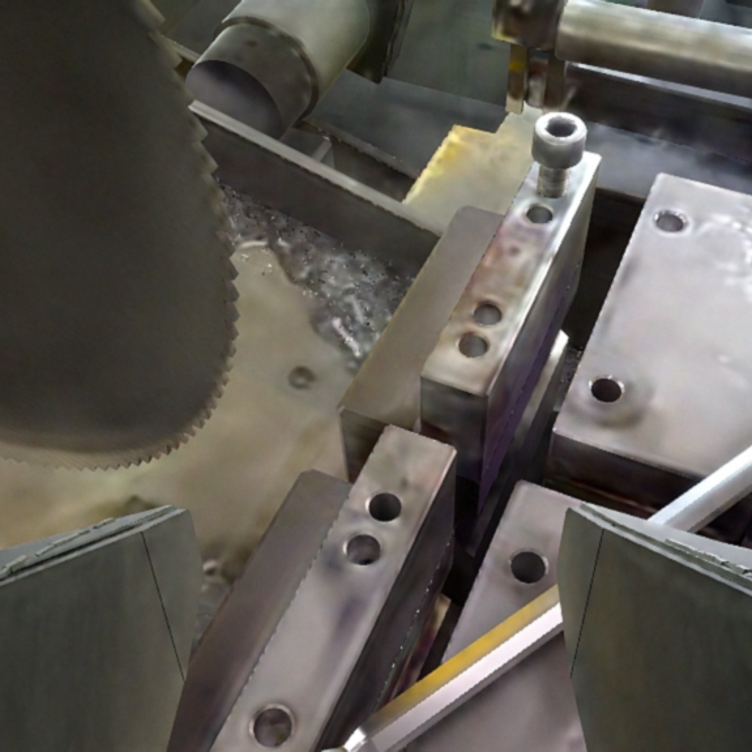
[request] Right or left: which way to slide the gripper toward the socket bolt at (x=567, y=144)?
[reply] right
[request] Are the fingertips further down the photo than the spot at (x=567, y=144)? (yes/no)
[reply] yes
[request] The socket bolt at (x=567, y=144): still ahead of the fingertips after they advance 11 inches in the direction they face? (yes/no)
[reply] no
